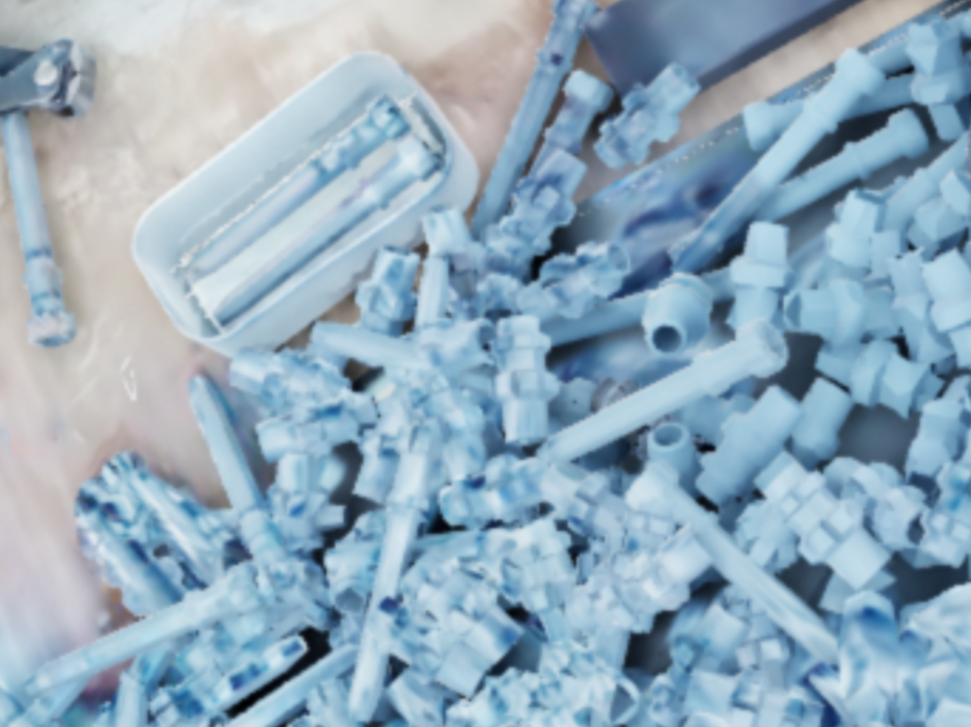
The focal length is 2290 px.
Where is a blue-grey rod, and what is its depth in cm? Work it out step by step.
Location: (44, 293)
Opposite edges: (8, 114), (54, 345)
Size in pixels = √((54 - 8)² + (345 - 114)²) = 236 px
Physical size ≈ 9.4 cm
Distance = focal length · physical size / size in pixels = 2290 · 9.4 / 236 = 91.2 cm
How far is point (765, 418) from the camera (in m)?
0.746
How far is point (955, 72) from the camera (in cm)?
78.9
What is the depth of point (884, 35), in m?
0.834
